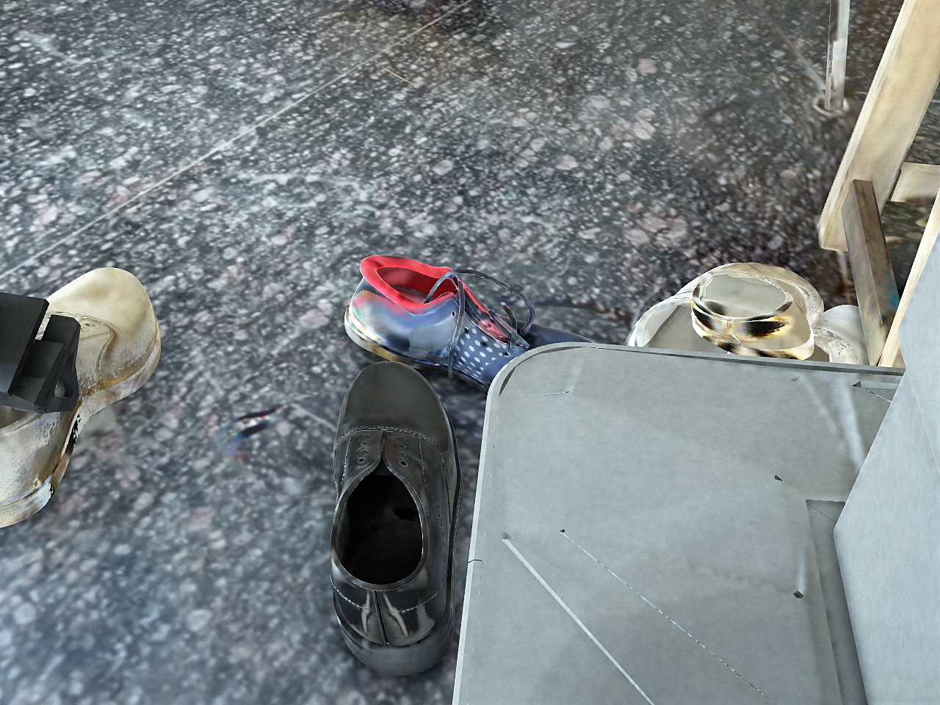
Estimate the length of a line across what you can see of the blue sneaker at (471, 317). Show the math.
True span ≈ 9.3 cm
Edges: (451, 377), (487, 274)
Span in the image = √((487 - 451)² + (377 - 274)²) = 109 px
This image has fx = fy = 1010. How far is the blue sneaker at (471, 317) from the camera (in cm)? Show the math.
Depth = focal length × true span / span in the image = 1010 × 9.3 / 109 = 86.2 cm
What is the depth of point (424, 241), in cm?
101.5
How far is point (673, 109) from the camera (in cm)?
121.6
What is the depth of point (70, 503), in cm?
76.8
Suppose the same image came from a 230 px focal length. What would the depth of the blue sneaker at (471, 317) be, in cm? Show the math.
Depth = focal length × true span / span in the image = 230 × 9.3 / 109 = 19.6 cm
